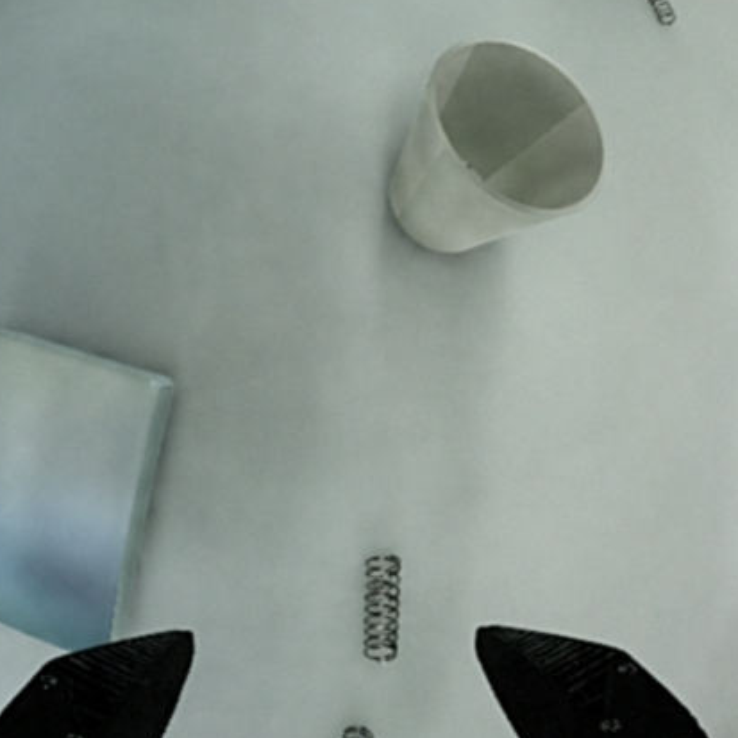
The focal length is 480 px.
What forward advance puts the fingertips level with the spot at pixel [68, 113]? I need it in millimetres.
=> 31 millimetres
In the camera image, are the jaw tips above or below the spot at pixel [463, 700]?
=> above
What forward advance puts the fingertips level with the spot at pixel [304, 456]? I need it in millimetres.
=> 45 millimetres
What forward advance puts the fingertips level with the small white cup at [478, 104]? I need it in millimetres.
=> 6 millimetres
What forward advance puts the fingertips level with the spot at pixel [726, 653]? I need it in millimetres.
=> 82 millimetres
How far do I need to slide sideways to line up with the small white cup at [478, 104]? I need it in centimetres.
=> right: 6.0 centimetres
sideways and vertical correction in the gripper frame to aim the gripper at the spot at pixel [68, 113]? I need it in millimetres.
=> left: 129 millimetres, then up: 217 millimetres
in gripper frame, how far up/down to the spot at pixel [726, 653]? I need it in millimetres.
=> down: 137 millimetres
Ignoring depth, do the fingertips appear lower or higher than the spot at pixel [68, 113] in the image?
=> lower
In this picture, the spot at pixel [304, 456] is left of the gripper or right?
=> left
